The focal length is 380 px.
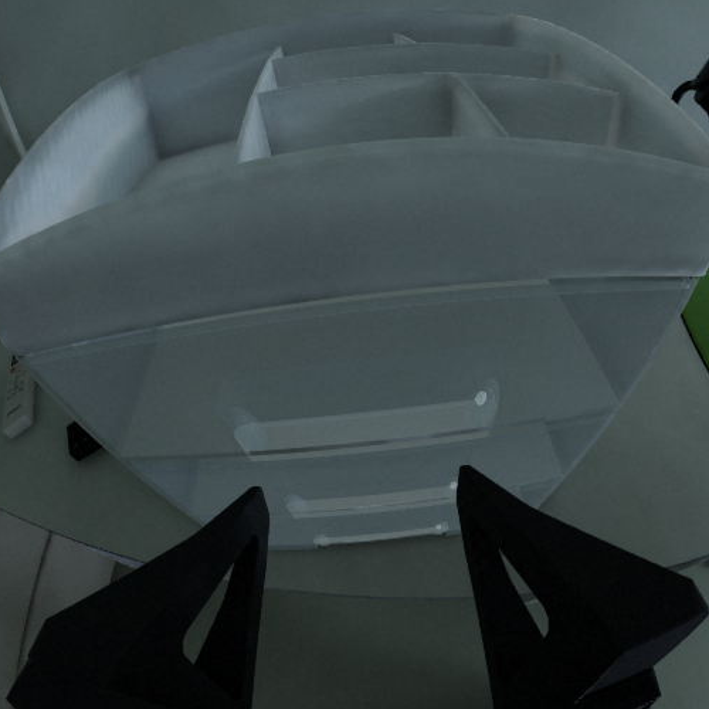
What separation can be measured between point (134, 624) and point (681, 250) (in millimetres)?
139

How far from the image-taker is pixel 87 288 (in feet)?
0.231

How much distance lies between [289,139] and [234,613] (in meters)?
0.137

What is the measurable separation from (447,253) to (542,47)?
0.504 ft

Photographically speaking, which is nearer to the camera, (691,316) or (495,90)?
(495,90)

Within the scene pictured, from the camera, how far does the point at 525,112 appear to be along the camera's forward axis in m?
0.097

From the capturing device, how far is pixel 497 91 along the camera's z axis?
9.3 cm

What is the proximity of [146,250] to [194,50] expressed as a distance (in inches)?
6.49

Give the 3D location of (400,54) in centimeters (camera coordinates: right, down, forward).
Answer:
(1.9, -12.1, 12.0)

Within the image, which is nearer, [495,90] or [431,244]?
[431,244]

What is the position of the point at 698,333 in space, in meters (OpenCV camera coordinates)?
(0.397, -0.029, 0.314)

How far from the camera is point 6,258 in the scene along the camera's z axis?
0.060 meters

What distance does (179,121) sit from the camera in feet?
0.553

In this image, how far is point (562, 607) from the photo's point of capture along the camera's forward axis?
0.144 ft

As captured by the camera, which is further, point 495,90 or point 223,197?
point 495,90

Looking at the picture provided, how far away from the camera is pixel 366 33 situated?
146 millimetres

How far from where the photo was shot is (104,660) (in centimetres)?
3.2
